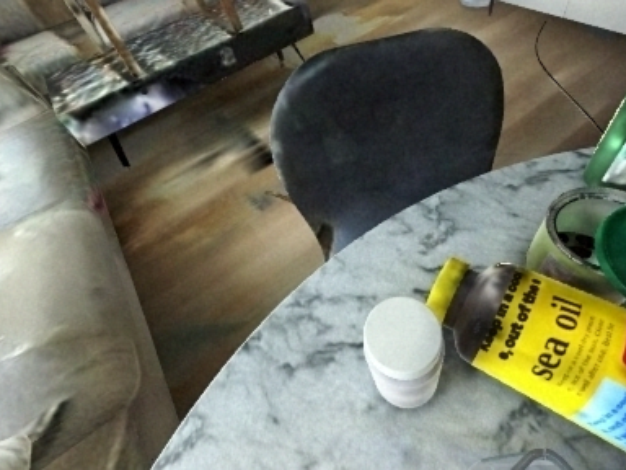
Report the depth value at the spot at pixel x=573, y=168. Use cm. Answer: 32.9 centimeters
what depth is the white container located at x=408, y=394 at
Use cm. Answer: 19.9 centimeters
The spot at pixel x=245, y=433 — depth? Use cm. Answer: 26.3 centimeters
Please estimate how far the white container located at x=408, y=394 lies from the spot at pixel x=573, y=168. Use cm. Answer: 31.8 centimeters
What's the camera's distance to the spot at pixel x=419, y=441? Use cm. Answer: 22.7 centimeters
Figure out whether the spot at pixel x=235, y=399 or the spot at pixel x=590, y=384 is nearer the camera. Answer: the spot at pixel x=590, y=384
Quick one: depth of the spot at pixel x=432, y=92? Use cm. Answer: 52.2 centimeters
